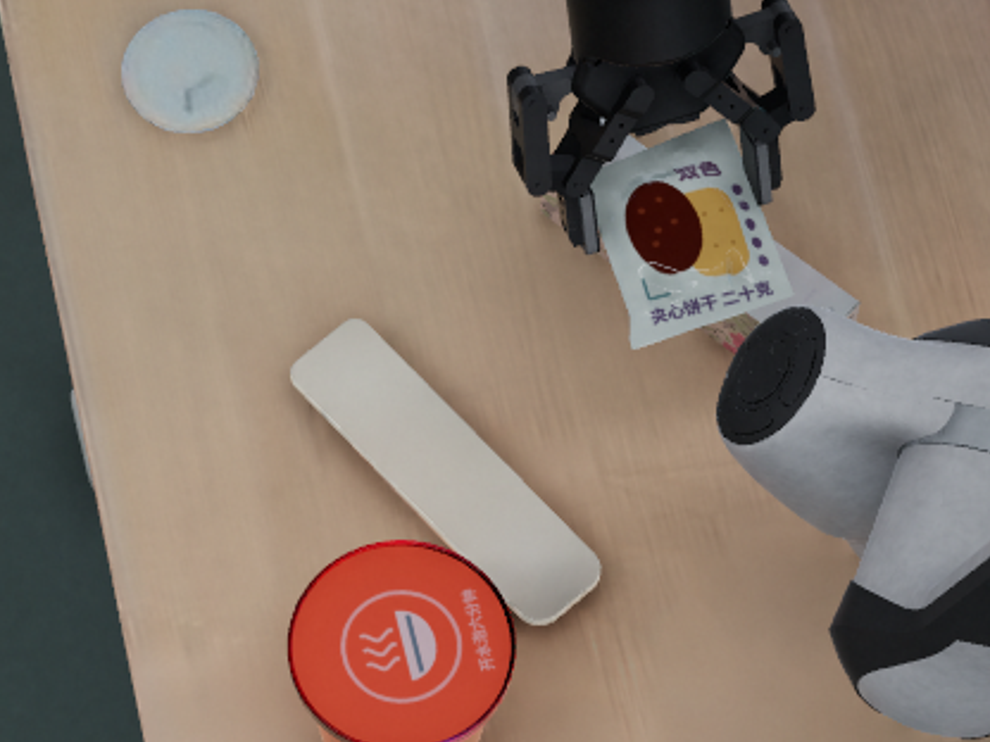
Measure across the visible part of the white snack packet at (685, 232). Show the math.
Real size: about 7.7 cm
Edge pixels: (609, 259), (758, 207)
Size in the image = sqrt((758 - 609)^2 + (259 - 207)^2) = 158 px
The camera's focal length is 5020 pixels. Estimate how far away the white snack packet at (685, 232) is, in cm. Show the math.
Depth = focal length * real size / size in the image = 5020 * 7.7 / 158 = 244.6 cm
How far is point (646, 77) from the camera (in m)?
2.340
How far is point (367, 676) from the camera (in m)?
2.439
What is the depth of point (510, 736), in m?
2.538
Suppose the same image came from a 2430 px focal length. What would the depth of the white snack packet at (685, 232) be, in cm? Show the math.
Depth = focal length * real size / size in the image = 2430 * 7.7 / 158 = 118.4 cm
